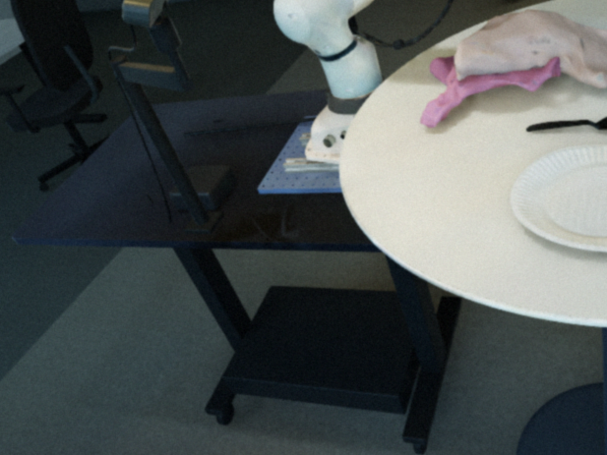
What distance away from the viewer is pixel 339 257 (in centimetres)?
260.3

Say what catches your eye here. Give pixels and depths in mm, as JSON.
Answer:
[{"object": "beige pink cloth", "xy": [514, 50], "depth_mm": 1033}, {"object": "white plate", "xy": [587, 177], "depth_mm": 833}]

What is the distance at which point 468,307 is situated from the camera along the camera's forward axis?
2.174 metres

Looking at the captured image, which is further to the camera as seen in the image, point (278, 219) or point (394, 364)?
point (394, 364)

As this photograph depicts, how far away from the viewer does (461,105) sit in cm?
108.2

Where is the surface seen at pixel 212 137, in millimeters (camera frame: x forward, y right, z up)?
(1753, -246, 245)

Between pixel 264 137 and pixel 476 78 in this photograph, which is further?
pixel 264 137

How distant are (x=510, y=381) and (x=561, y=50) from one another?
3.884ft

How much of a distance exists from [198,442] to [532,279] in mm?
1642

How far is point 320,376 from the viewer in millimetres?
1895

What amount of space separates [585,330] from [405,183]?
129.2cm

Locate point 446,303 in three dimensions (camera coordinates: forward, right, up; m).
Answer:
(2.075, 0.474, -0.252)

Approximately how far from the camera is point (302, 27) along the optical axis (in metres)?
1.129

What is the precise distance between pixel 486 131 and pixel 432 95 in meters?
0.176

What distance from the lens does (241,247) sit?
1.352 metres

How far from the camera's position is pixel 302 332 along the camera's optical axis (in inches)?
81.02

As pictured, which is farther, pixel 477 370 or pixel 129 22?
pixel 477 370

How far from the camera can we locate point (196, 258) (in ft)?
6.321
